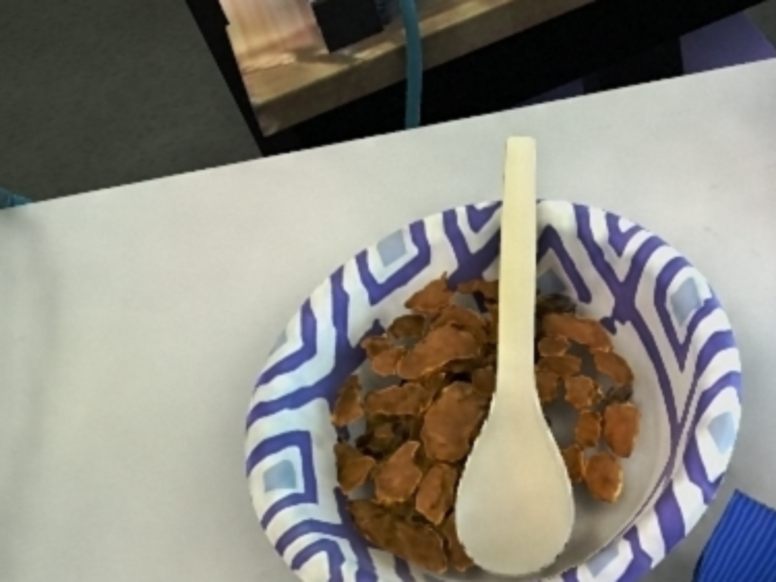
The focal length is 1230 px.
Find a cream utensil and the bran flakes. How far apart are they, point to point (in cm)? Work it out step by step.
Cream utensil: pixel (495, 493), depth: about 37.4 cm
Bran flakes: pixel (390, 520), depth: about 37.5 cm
Difference across the image: about 3.3 cm
Depth difference = 37.5 - 37.4 = 0.1 cm
Total distance = sqrt(difference across the image^2 + depth difference^2) = sqrt(3.3^2 + 0.1^2) = 3.3 cm
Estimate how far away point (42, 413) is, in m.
0.45
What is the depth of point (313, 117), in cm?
73.6
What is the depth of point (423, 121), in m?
0.78
